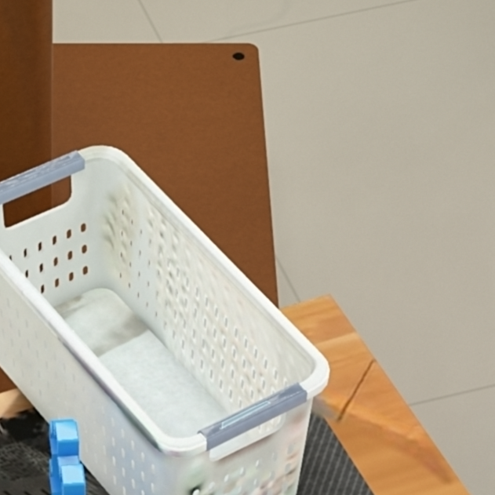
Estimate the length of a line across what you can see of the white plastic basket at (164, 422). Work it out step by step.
Real span ~ 17.2 cm
Edge pixels: (47, 421), (231, 262)
Apparent span = sqrt((231 - 47)**2 + (421 - 262)**2) = 243 px
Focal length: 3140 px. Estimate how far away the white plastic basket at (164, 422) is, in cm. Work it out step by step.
Depth = focal length * real span / apparent span = 3140 * 17.2 / 243 = 222.3 cm
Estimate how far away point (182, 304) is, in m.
2.16
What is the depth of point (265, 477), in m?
2.06
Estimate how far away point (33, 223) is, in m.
2.18
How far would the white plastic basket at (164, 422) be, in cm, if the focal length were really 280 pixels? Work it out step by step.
Depth = focal length * real span / apparent span = 280 * 17.2 / 243 = 19.8 cm
